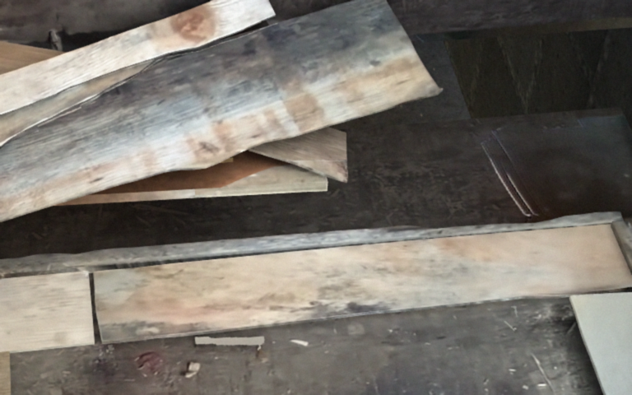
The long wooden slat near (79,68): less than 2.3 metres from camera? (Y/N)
Y
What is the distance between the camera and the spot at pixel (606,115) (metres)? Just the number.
1.51
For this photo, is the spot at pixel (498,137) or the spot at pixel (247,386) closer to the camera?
spot at pixel (247,386)
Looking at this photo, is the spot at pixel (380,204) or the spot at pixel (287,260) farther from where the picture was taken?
spot at pixel (380,204)
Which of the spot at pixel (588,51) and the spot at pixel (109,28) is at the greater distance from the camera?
spot at pixel (588,51)
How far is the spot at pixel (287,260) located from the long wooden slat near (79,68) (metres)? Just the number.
0.21
